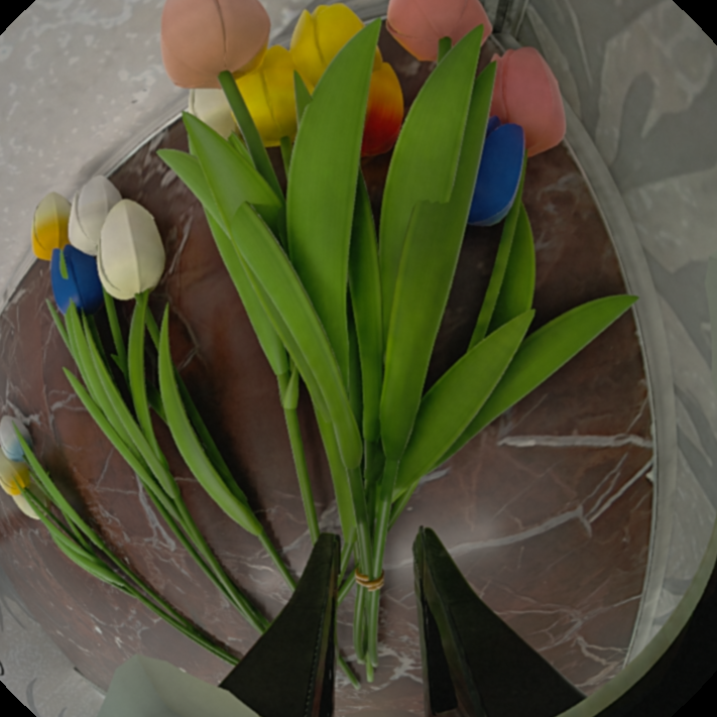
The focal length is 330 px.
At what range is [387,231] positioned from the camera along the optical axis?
79 mm

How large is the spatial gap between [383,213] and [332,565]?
0.09m

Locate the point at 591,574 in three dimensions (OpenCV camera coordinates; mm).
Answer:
(127, 117, 120)

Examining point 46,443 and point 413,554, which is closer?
point 413,554

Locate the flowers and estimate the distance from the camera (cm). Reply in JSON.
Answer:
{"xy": [196, 55], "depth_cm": 5.1}

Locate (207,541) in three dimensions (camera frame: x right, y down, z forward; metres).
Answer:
(-0.085, 0.103, 0.153)

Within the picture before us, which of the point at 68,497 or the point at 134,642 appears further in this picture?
the point at 134,642

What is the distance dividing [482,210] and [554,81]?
0.07m

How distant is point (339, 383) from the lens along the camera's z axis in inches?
3.16

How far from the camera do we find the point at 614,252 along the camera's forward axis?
104 mm

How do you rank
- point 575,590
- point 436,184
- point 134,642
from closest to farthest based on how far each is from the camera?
point 436,184 < point 575,590 < point 134,642

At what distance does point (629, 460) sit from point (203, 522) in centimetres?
21.9

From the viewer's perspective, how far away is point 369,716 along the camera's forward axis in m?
0.16

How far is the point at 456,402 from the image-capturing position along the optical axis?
9.6 centimetres

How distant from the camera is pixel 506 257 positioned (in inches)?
4.06

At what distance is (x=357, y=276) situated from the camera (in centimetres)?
9.0

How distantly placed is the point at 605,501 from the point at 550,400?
2.57 inches

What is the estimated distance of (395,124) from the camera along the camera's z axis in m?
0.10
